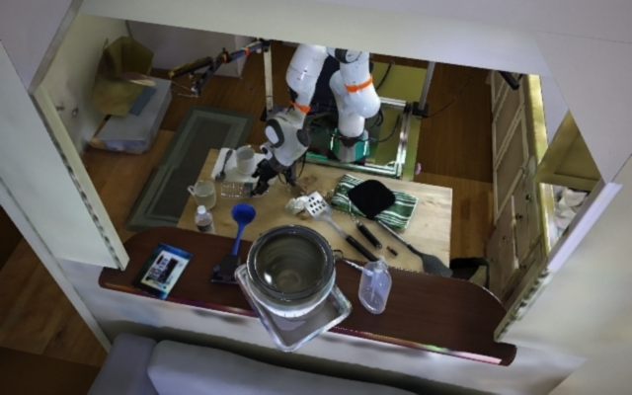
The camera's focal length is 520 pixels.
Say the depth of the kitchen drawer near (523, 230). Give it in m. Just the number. 2.46
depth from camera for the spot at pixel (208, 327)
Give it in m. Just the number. 1.97
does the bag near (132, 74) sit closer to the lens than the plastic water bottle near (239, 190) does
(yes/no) no
